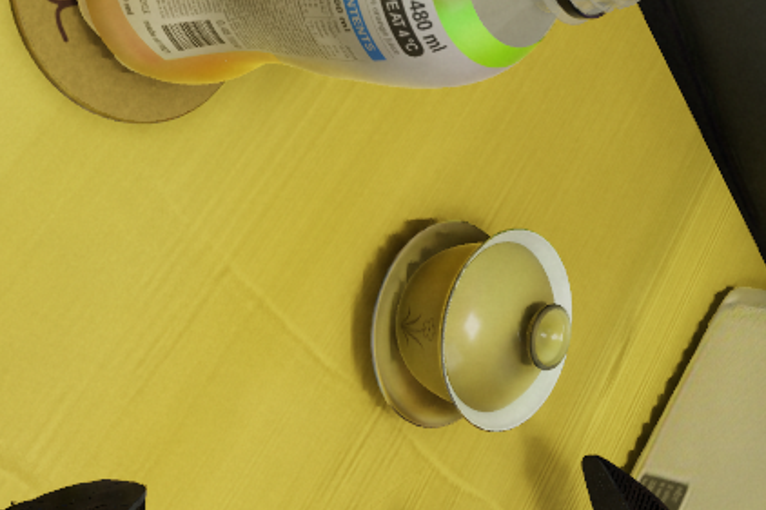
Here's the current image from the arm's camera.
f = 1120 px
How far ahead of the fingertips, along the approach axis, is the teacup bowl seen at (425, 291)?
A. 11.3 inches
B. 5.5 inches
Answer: A
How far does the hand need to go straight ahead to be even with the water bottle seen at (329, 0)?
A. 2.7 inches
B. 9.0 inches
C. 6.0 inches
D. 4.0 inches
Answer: D
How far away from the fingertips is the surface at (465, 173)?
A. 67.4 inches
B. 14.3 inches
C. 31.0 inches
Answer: B
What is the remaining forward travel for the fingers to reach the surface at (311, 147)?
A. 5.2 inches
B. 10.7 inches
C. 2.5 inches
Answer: B
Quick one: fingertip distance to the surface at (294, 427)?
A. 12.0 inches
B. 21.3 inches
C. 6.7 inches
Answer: A
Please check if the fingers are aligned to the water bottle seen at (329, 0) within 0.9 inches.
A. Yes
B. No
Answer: B
